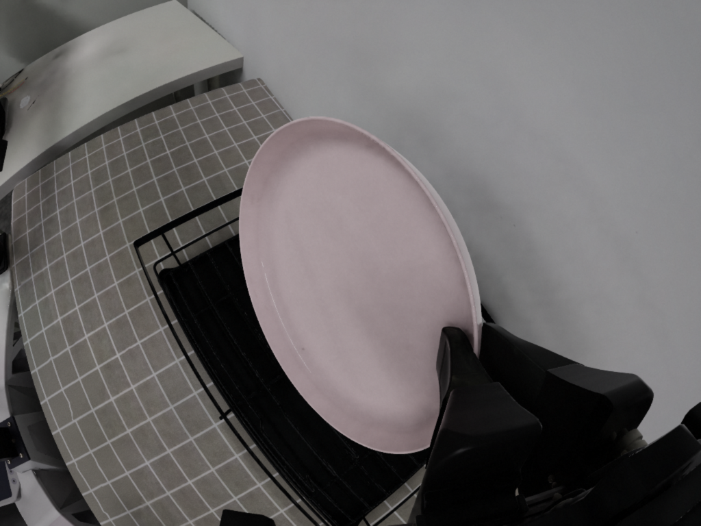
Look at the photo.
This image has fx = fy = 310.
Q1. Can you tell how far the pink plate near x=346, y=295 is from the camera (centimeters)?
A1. 16.4 cm

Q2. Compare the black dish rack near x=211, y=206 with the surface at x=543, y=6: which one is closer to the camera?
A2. The surface at x=543, y=6

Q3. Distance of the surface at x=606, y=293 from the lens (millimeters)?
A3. 205 mm

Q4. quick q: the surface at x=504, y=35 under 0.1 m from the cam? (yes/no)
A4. No

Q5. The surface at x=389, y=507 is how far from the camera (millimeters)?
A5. 326 mm

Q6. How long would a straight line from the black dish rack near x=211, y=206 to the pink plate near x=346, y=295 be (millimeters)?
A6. 215 mm

